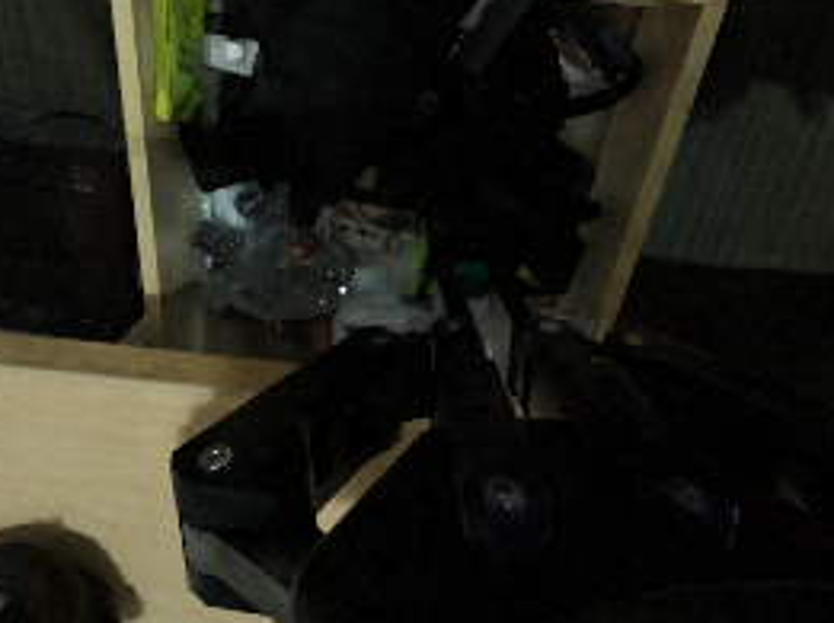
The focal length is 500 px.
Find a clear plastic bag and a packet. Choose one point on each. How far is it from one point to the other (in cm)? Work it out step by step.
Clear plastic bag: at (276, 282), depth ≈ 38.6 cm
Packet: at (362, 231), depth ≈ 40.2 cm
Difference in the image plane ≈ 7.7 cm
Depth difference = 40.2 - 38.6 = 1.6 cm
Straight-line distance = √(difference in the image plane² + depth difference²) = √(7.7² + 1.6²) = 7.9 cm
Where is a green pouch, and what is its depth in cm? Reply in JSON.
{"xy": [177, 65], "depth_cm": 31.3}
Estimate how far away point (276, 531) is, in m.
0.08
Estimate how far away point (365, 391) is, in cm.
11.9
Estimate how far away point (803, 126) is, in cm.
87.2
